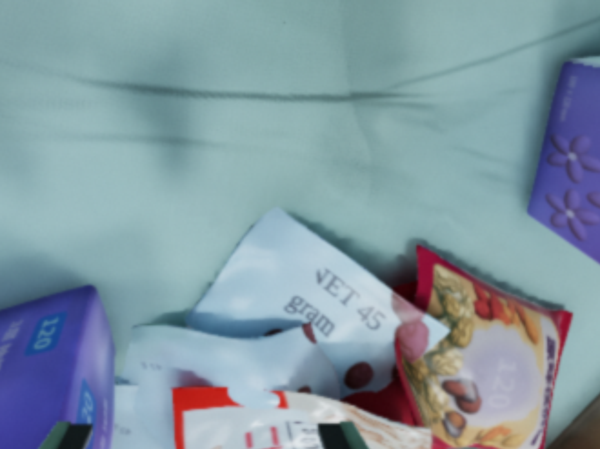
Of the small white snack sachet seen at (173, 346) and the spot at pixel (528, 269), the camera is closer to the small white snack sachet seen at (173, 346).
The spot at pixel (528, 282) lies at roughly 14.8 inches from the camera.
Of the spot at pixel (528, 189) and the spot at pixel (591, 55), the more distant from the viewpoint is the spot at pixel (528, 189).
The depth of the spot at pixel (551, 293) is 15.6 inches.
The camera is separated from the spot at pixel (493, 62) by 9.2 inches.
The spot at pixel (515, 360) lies at roughly 13.0 inches from the camera.
